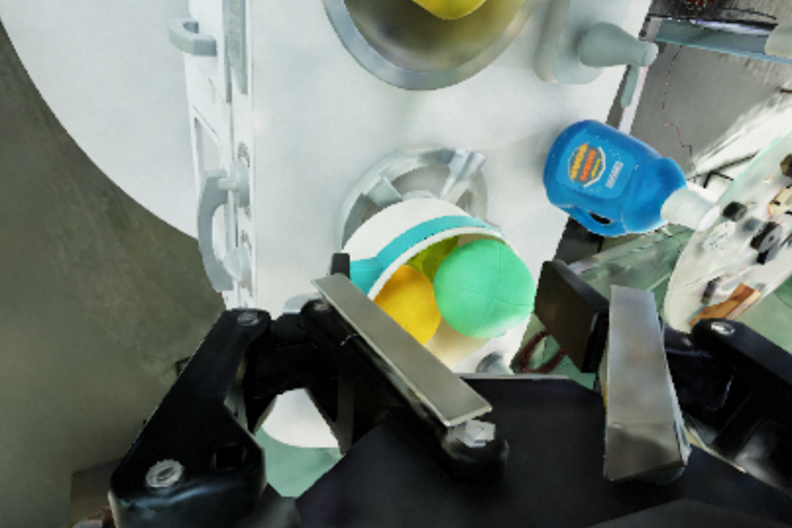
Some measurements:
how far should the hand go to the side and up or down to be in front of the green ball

Right by 3.9 cm, down by 4.1 cm.

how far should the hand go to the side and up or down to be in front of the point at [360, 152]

Left by 2.9 cm, up by 1.8 cm.

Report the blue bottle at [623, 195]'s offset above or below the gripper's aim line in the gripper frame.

Down by 1.3 cm.

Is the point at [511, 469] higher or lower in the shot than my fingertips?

Lower.

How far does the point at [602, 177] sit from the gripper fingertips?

Approximately 23.5 cm.

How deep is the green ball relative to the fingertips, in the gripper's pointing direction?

Approximately 8.1 cm.

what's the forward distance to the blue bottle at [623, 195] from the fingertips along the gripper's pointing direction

Approximately 16.1 cm.

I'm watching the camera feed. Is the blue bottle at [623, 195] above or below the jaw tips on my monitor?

Above.

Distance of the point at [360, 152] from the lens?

Approximately 31.2 cm.

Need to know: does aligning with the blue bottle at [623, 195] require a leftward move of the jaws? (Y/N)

N.

